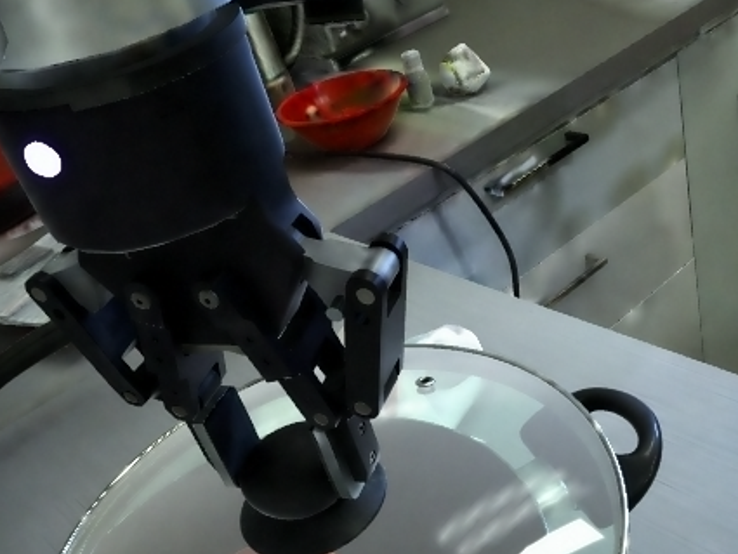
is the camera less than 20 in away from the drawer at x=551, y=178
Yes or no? No
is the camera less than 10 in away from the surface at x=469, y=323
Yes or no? No
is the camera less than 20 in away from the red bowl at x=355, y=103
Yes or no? No
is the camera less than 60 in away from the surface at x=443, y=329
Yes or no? Yes
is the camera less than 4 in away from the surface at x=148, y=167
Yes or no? No
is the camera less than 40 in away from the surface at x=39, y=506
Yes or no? Yes
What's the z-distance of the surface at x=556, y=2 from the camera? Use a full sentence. The distance between the lens and the surface at x=556, y=2 is 56.8 in.
